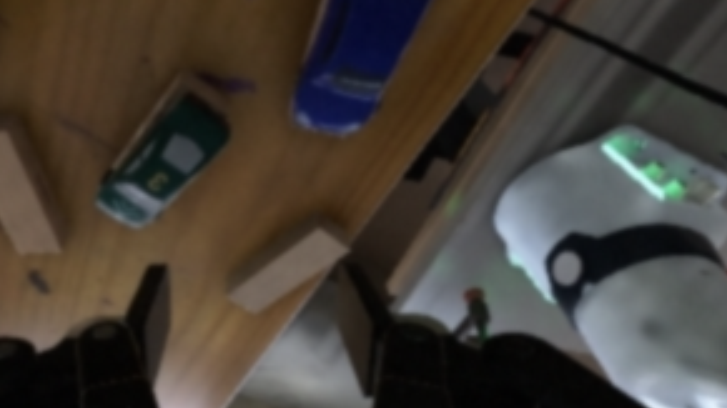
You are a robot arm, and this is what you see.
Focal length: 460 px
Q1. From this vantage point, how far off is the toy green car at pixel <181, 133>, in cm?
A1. 17.2 centimeters

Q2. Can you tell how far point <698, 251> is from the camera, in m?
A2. 0.451 meters

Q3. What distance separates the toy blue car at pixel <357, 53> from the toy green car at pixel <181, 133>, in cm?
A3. 7.1 centimeters

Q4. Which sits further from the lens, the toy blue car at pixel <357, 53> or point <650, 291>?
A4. point <650, 291>

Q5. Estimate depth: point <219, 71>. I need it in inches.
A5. 7.5 inches

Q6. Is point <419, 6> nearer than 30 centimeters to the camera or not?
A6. yes

